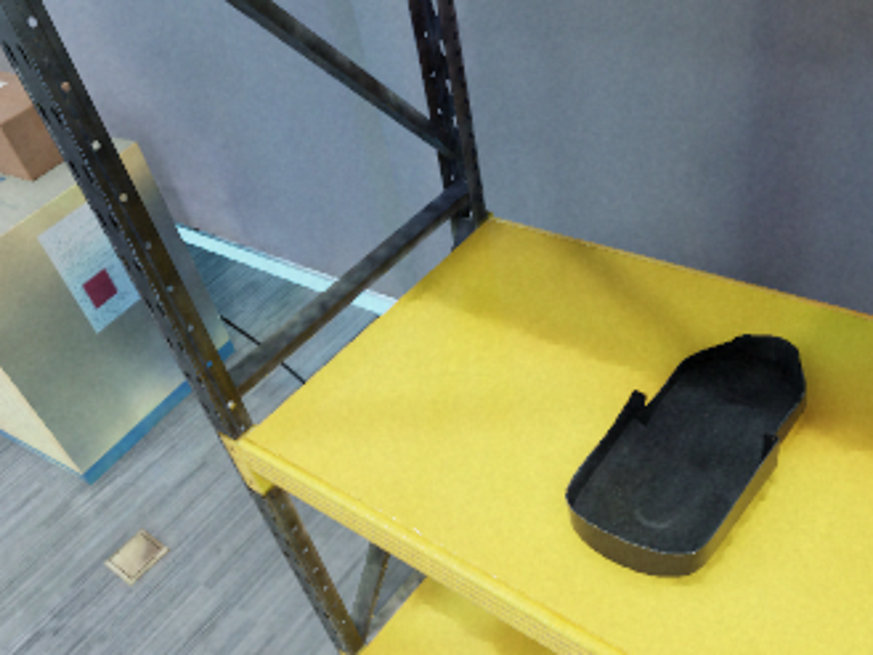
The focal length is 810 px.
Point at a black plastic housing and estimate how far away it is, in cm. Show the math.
Location: (651, 452)
Opposite edges: (627, 400), (757, 492)
Span in the image = √((757 - 627)² + (492 - 400)²) = 159 px
Physical span ≈ 15.5 cm
Depth = focal length · physical span / span in the image = 810 · 15.5 / 159 = 79.0 cm
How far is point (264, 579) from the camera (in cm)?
176.0
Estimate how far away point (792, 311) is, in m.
0.901
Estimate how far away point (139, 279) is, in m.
0.788
